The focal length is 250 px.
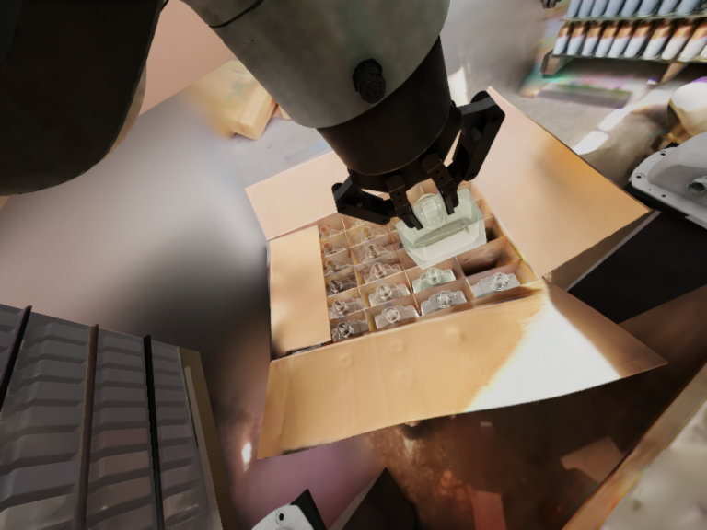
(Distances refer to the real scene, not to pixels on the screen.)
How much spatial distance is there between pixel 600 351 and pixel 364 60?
41.5 cm

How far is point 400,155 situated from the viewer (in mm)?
134

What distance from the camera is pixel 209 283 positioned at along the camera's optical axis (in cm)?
166.9

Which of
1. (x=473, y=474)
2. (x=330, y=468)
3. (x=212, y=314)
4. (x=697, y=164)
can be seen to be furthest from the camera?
(x=212, y=314)

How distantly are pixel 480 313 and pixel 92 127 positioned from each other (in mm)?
470

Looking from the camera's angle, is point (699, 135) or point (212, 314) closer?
point (699, 135)

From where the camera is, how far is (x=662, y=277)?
53.6 centimetres

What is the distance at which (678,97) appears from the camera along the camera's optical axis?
92.8 centimetres

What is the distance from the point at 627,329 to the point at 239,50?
1.310 m

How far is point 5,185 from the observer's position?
6.3cm

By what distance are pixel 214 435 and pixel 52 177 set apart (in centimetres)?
137.9

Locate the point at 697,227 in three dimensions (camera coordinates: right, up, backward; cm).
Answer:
(61.7, 6.7, -44.0)

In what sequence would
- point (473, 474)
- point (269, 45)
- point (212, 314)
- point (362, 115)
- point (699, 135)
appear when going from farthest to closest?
point (212, 314) → point (473, 474) → point (699, 135) → point (362, 115) → point (269, 45)

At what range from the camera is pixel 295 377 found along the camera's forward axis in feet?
1.580

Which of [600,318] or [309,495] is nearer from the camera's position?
[600,318]

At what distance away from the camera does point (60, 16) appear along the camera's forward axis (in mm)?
44

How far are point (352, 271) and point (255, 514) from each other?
1.002 m

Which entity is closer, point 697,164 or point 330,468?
point 697,164

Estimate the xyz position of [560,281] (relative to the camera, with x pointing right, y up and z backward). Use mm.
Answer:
(859, -67, -1019)

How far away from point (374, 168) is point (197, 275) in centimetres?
197.5

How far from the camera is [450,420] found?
873 millimetres

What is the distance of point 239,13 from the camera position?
74mm

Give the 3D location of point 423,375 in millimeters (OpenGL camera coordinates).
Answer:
(112, -176, -388)
